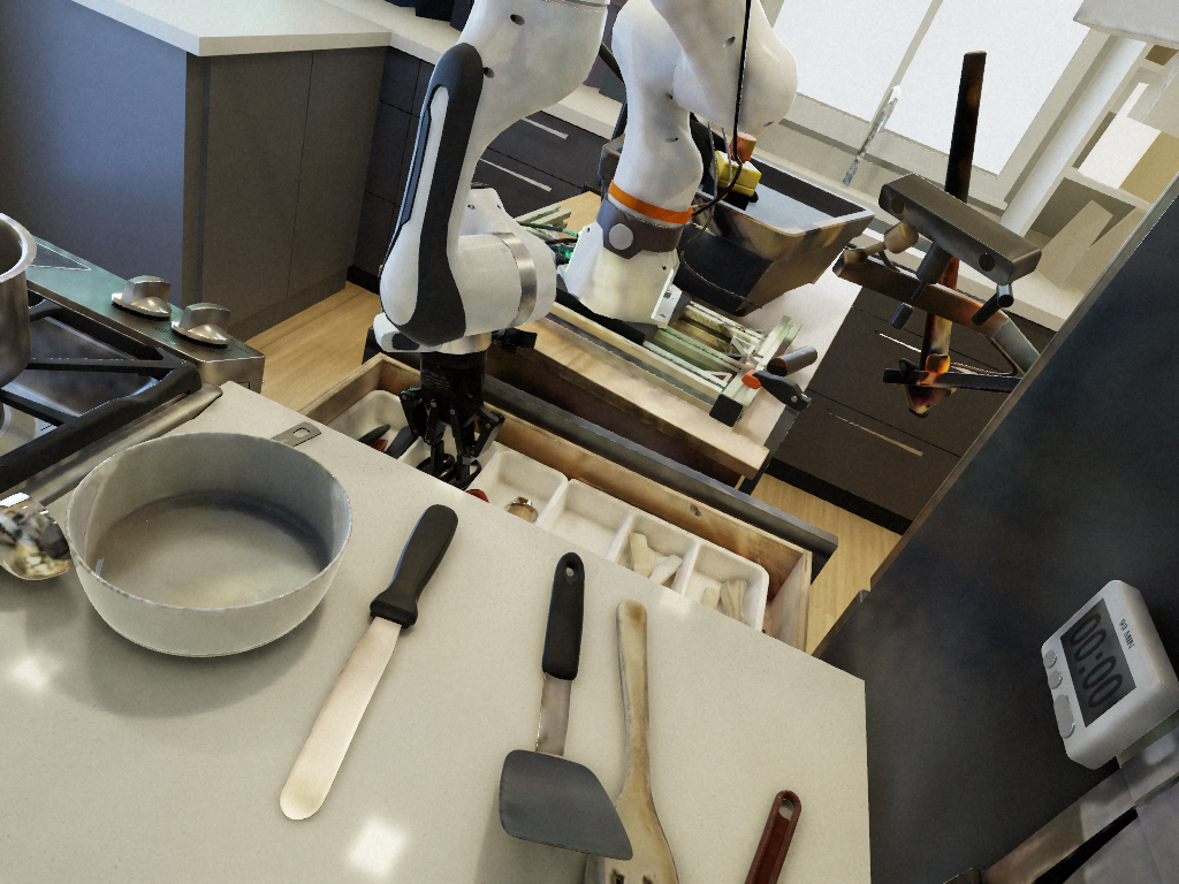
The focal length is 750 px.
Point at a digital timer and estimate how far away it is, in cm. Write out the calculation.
Location: (1092, 655)
Opposite edges: (1052, 697), (1164, 649)
Size in the image = √((1164 - 1052)² + (697 - 649)²) = 122 px
Actual size ≈ 6.1 cm
Distance from the camera = focal length · actual size / size in the image = 750 · 6.1 / 122 = 37.5 cm
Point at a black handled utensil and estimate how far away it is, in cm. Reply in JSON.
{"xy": [369, 670], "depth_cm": 52.7}
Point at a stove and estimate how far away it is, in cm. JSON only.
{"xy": [38, 459], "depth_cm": 54.4}
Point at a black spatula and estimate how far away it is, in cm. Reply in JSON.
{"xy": [572, 798], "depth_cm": 46.7}
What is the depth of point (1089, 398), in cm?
53.3
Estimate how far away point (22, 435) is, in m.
0.636
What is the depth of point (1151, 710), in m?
0.333
